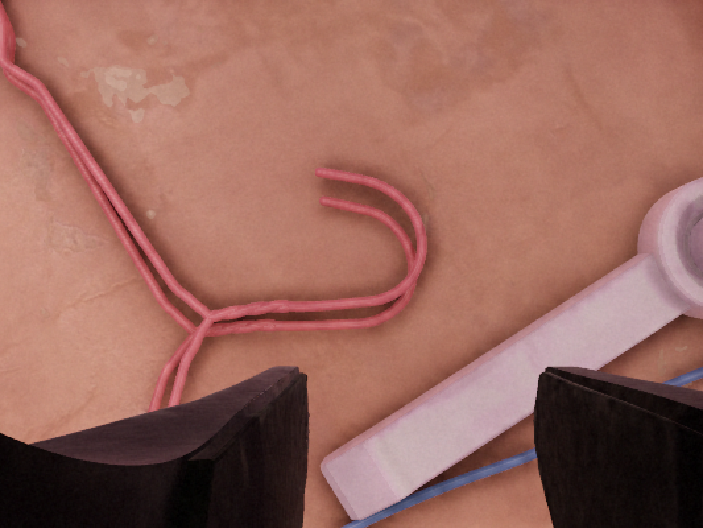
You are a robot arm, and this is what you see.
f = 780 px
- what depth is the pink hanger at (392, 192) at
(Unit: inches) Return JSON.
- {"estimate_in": 13.4}
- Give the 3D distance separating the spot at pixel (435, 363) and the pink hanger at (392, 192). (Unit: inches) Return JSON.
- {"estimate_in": 3.0}
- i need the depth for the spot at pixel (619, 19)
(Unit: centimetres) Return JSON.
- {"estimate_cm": 35.3}
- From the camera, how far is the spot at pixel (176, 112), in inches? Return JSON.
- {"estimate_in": 14.1}
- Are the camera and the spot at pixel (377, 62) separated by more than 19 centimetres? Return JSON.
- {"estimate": true}
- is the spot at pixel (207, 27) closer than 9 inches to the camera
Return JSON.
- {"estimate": false}
